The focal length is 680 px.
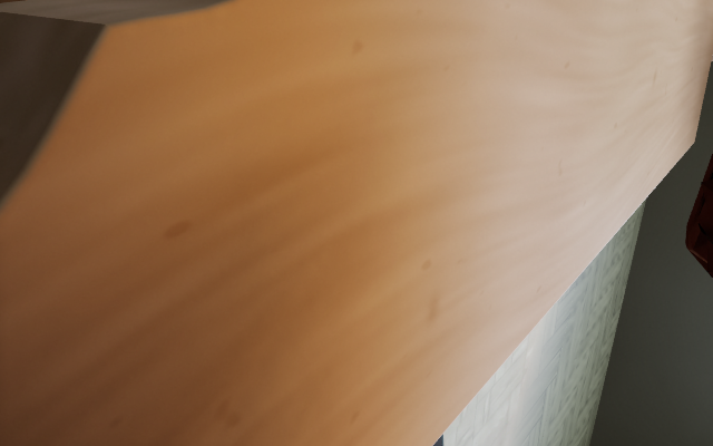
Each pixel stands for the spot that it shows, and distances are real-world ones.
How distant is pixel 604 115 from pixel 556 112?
5.5cm

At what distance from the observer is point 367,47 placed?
0.113m

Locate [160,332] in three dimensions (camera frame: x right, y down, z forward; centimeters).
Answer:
(-2.6, 1.4, 8.9)

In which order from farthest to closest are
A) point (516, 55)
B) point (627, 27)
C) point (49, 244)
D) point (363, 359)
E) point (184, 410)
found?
point (627, 27) → point (516, 55) → point (363, 359) → point (184, 410) → point (49, 244)

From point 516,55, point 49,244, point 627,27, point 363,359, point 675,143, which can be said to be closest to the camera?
point 49,244

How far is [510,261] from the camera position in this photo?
198mm

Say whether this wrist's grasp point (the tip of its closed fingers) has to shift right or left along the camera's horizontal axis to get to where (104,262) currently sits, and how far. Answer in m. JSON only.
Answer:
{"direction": "left", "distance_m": 0.026}

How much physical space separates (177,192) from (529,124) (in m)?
0.123

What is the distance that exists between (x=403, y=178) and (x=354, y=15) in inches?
1.44

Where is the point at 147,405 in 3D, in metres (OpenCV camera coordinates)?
(-0.028, 0.024, 0.090)

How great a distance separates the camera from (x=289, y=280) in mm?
110

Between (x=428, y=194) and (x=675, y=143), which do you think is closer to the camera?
(x=428, y=194)

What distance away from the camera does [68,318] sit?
0.077m

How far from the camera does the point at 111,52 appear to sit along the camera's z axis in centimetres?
7.4

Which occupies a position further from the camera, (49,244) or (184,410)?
(184,410)

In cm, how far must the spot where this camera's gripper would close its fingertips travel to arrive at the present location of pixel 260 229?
2.7

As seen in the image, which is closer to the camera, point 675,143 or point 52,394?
point 52,394

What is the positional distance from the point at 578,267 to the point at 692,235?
193 mm

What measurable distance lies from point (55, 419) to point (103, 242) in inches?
0.83

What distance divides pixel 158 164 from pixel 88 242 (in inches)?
0.49

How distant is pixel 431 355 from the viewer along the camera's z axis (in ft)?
0.543

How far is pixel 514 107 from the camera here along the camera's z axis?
173mm

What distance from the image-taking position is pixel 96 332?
8.1cm

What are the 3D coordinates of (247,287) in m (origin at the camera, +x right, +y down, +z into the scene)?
(-0.016, 0.010, 0.102)

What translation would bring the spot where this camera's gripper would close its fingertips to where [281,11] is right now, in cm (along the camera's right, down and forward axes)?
(-0.7, -2.5, 1.8)

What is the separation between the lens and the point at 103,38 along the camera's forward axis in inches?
2.88

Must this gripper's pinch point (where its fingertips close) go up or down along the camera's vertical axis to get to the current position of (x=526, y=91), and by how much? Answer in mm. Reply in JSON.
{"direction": "up", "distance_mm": 30}
